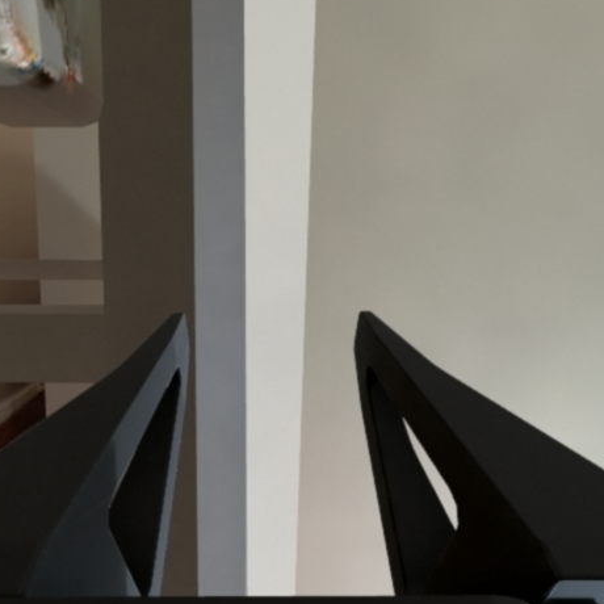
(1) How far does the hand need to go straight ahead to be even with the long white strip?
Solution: about 0.8 centimetres
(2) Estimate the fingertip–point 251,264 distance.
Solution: about 1.8 centimetres
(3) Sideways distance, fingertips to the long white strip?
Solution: 0.3 centimetres to the right
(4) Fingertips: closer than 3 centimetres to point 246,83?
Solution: no
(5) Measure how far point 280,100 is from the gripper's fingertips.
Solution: about 5.9 centimetres
